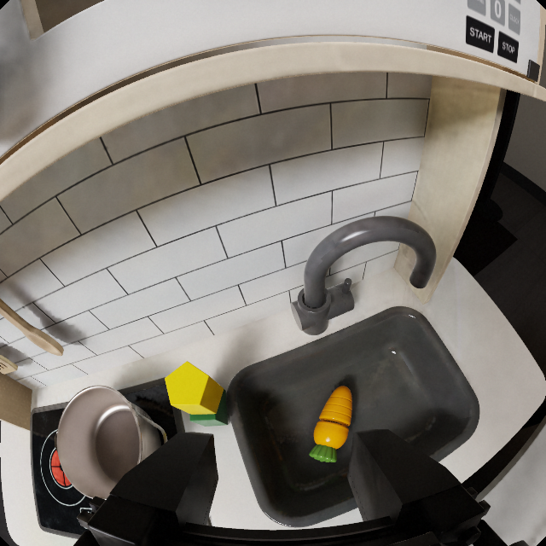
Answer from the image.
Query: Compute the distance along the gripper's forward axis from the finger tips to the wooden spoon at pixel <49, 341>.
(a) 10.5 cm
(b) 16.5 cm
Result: (a) 10.5 cm
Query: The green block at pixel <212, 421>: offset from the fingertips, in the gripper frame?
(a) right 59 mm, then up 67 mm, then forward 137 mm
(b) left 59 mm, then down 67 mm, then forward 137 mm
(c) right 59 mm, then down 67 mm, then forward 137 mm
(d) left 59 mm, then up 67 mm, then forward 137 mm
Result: (b) left 59 mm, then down 67 mm, then forward 137 mm
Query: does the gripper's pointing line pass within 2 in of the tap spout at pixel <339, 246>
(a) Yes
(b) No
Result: (b) No
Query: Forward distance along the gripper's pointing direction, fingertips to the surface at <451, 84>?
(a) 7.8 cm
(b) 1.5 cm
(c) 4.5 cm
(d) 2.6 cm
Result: (c) 4.5 cm
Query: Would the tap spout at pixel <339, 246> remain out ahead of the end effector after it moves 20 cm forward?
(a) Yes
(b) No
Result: (b) No
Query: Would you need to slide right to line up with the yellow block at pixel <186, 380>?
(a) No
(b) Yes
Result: (a) No
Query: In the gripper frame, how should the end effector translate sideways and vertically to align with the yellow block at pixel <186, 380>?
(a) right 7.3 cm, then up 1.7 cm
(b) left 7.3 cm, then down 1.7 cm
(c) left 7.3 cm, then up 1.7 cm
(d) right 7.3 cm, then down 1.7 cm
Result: (b) left 7.3 cm, then down 1.7 cm
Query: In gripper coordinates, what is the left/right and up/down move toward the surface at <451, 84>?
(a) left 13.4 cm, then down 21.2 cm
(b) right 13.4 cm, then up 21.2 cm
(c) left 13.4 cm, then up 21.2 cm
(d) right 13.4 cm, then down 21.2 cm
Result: (b) right 13.4 cm, then up 21.2 cm
